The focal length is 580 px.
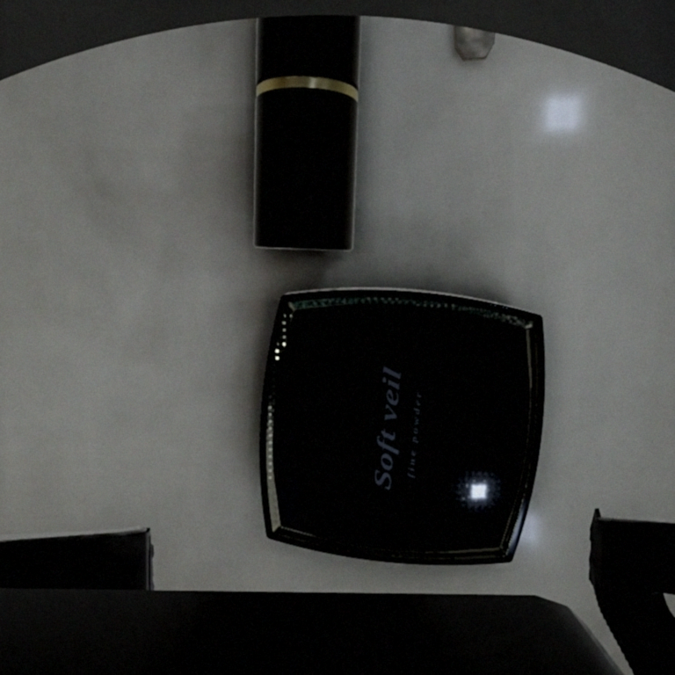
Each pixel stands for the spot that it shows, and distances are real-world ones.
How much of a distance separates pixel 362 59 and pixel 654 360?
0.362 feet

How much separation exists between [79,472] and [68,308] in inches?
1.89

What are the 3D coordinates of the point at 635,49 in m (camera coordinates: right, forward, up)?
(0.008, 0.015, 0.008)

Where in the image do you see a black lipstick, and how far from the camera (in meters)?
(312, 116), 0.127 meters

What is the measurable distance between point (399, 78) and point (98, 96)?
0.080 m

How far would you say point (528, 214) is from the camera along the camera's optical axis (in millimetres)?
152

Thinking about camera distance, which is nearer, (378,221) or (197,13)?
(197,13)

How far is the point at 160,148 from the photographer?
155 mm

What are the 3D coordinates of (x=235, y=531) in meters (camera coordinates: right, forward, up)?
(-0.030, 0.169, -0.056)

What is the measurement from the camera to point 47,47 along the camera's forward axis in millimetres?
15

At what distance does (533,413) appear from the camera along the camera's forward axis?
136 mm

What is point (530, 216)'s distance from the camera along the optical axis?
152 mm

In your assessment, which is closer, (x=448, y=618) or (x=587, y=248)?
(x=448, y=618)

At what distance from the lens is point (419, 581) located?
167 mm

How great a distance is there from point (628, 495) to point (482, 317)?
0.072 meters

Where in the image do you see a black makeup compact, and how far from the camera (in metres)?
(369, 431), 0.138 metres

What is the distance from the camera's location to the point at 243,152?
15.4 centimetres

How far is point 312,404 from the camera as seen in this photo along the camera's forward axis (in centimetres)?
13.9

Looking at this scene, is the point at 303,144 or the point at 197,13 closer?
the point at 197,13
